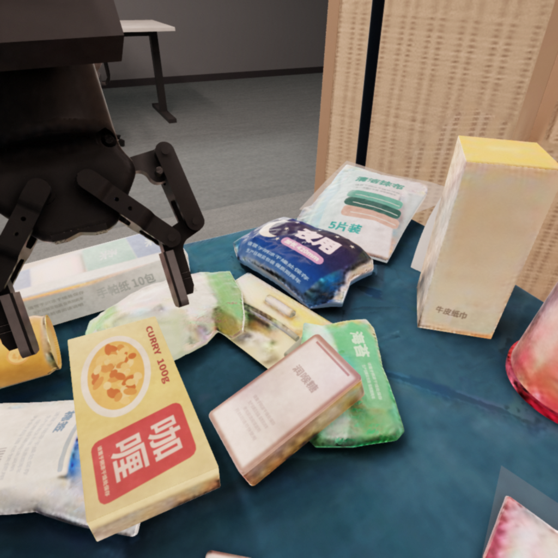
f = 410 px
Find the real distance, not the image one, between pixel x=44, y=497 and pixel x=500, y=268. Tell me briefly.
Best guess: 41.8 centimetres.
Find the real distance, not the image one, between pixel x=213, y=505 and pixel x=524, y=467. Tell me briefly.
Best guess: 24.2 centimetres.
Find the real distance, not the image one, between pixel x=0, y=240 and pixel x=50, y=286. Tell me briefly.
Best guess: 22.3 centimetres.
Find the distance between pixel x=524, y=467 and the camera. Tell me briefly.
It's 32.2 centimetres away.
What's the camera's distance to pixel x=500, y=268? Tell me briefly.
39.0 centimetres, roughly.
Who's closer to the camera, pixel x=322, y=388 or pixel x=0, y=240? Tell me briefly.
Pixel x=0, y=240 is nearer.
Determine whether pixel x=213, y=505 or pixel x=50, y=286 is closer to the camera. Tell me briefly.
Pixel x=213, y=505 is nearer.
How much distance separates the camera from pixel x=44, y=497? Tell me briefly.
I'd say 28.0 centimetres.
